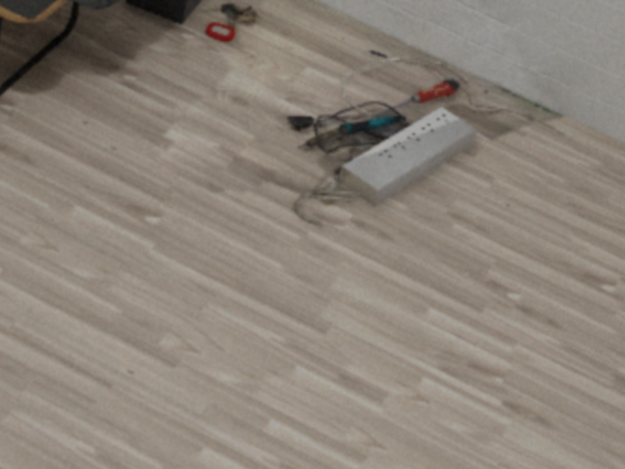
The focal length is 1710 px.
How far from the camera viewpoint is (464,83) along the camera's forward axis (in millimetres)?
3922

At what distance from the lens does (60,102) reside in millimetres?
3572

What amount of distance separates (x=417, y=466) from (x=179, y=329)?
1.663ft

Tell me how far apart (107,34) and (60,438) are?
46.72 inches

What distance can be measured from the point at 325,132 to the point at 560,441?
923 mm

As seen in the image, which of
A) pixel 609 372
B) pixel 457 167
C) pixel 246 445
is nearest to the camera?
pixel 246 445

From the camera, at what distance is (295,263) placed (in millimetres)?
3340

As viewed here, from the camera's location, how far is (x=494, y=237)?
3.523 metres

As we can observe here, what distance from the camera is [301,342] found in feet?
10.430

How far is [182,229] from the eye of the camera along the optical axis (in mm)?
3349

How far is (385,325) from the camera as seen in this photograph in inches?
128.29

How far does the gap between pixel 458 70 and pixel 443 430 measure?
3.769 ft

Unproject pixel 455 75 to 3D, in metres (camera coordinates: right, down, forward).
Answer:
(0.331, -0.368, 3.937)

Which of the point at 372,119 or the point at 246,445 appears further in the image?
the point at 372,119

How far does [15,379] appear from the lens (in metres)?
2.972

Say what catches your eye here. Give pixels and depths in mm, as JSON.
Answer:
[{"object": "white power strip", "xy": [423, 143], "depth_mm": 3641}]

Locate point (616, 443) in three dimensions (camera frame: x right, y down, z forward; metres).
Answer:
(0.561, 0.386, 3.143)
